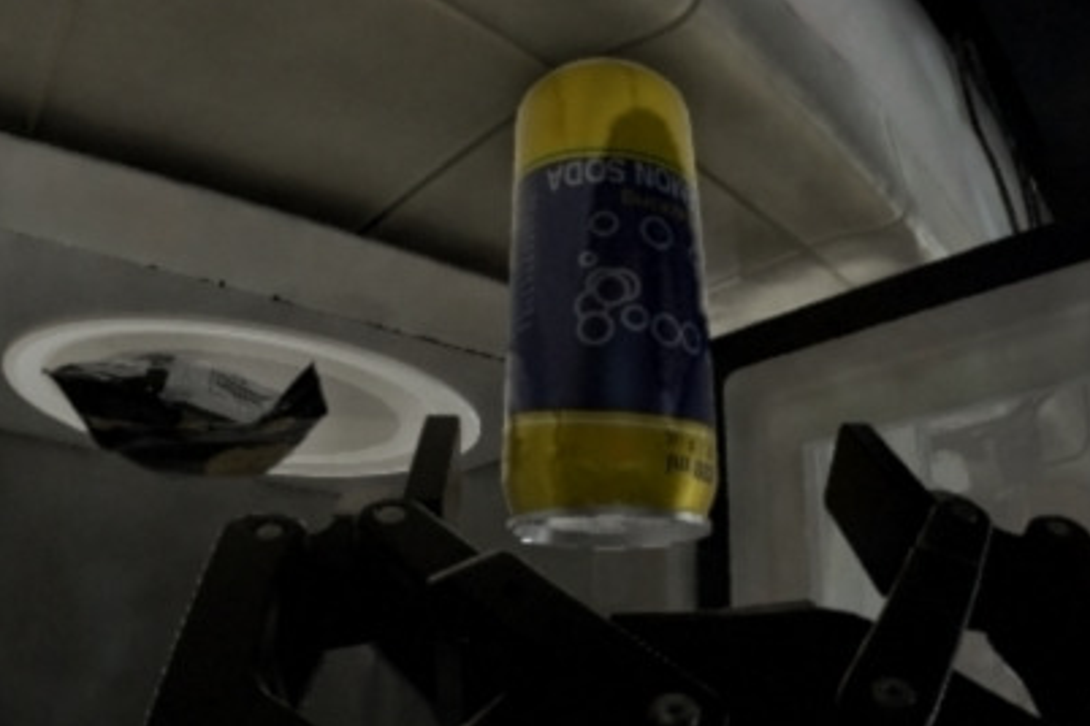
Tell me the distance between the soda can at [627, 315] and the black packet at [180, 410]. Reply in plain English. The black packet at [180, 410] lies at a distance from the soda can at [627, 315] of about 18.5cm.
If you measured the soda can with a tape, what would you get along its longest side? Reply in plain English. In the real world, the longest dimension of the soda can is about 15.1cm.
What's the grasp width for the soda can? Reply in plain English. The span of the soda can from edge to edge is 5.5cm.
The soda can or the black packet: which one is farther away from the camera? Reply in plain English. Out of the soda can and the black packet, the one further from the camera is the black packet.
